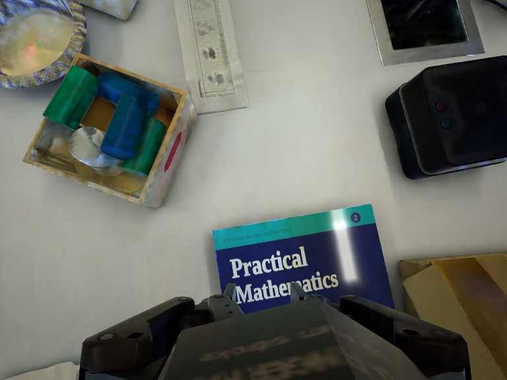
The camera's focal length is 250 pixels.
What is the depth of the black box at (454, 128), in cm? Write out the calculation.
Actual size ≈ 12.5 cm
Opposite edges: (442, 64), (463, 170)
Size in pixels = sqrt((463 - 442)^2 + (170 - 64)^2) = 108 px
Distance from the camera = focal length * actual size / size in pixels = 250 * 12.5 / 108 = 28.9 cm
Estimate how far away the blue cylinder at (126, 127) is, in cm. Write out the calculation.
Actual size ≈ 6.6 cm
Opposite edges: (114, 158), (138, 98)
Size in pixels = sqrt((138 - 114)^2 + (158 - 98)^2) = 65 px
Distance from the camera = focal length * actual size / size in pixels = 250 * 6.6 / 65 = 25.4 cm
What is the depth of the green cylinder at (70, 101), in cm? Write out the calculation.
Actual size ≈ 6.1 cm
Opposite edges: (58, 123), (88, 72)
Size in pixels = sqrt((88 - 58)^2 + (123 - 72)^2) = 59 px
Distance from the camera = focal length * actual size / size in pixels = 250 * 6.1 / 59 = 25.8 cm
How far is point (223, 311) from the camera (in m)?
0.105
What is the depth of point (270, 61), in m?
0.349
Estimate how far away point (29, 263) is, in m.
0.299
